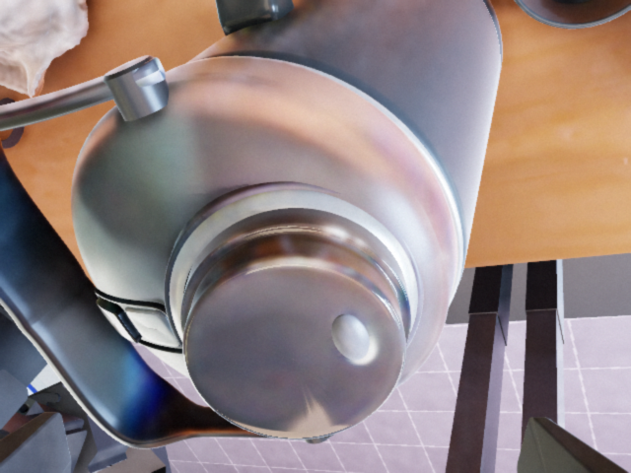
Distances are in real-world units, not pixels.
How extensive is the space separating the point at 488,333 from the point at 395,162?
842 mm

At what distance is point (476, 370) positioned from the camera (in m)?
0.877

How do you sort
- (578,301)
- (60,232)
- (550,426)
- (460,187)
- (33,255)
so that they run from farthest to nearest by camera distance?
(578,301)
(60,232)
(33,255)
(460,187)
(550,426)

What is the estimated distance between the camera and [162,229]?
0.161 m

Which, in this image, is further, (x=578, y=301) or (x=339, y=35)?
(x=578, y=301)

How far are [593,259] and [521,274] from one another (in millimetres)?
157

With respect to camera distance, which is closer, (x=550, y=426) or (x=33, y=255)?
(x=550, y=426)

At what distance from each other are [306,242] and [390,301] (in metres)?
0.024

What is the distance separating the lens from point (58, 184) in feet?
1.716

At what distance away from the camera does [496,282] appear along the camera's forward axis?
1.027 m

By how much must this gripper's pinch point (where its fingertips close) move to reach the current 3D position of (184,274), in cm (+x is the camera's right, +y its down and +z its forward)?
(-3.2, -2.8, 4.7)

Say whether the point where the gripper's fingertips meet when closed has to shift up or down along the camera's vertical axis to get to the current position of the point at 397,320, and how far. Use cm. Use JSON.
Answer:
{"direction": "up", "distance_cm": 1.8}

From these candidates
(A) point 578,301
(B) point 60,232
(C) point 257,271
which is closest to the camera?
(C) point 257,271

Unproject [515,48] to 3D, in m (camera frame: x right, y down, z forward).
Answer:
(0.116, -0.110, 0.331)

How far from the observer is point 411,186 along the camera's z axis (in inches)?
6.01

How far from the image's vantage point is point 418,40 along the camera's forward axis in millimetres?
209

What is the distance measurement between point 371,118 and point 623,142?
253mm

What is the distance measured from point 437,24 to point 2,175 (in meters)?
0.178

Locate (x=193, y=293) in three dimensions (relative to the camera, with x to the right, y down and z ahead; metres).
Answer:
(-0.031, 0.014, 0.145)

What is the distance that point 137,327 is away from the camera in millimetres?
194

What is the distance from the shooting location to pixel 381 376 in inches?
5.53

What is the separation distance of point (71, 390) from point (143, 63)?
14.7 centimetres

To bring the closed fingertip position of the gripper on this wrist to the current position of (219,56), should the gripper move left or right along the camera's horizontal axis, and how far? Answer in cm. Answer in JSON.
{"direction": "left", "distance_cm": 2.6}

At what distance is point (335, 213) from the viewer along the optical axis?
145mm

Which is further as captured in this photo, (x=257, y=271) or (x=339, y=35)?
(x=339, y=35)

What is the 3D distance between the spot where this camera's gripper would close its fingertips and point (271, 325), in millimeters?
33

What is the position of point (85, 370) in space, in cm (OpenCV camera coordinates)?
(-9.4, 5.5, 23.2)
